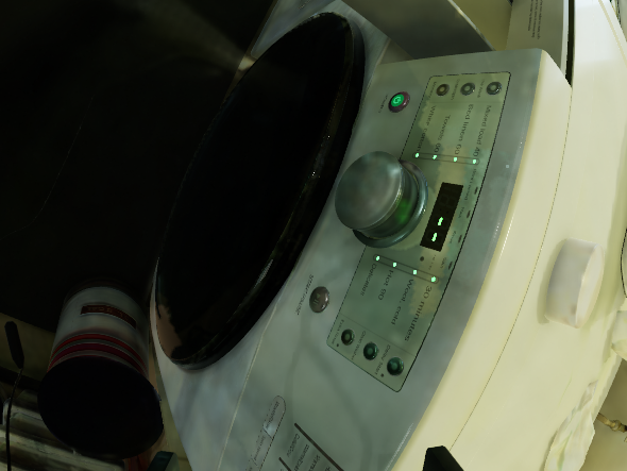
which closer to fingertip, the washing machine dial knob at [371, 185] or pixel [556, 158]
Tell me briefly. -> The nearer one: the washing machine dial knob at [371, 185].
Vertical offset of the washing machine at [300, 132] w.r.t. gripper axis, end-effector frame. Round it. Answer in a sentence. -> You need 7 inches up.
Shift needed to aim at pixel [258, 94], excluding any forward motion? Round it. Tell me briefly. -> Just 2 inches to the left and 11 inches up.
How far forward, along the gripper's axis, is the washing machine at [300, 132] from the tips of the jaws? Round it. Answer in a sentence. -> The washing machine at [300, 132] is 7 inches ahead.
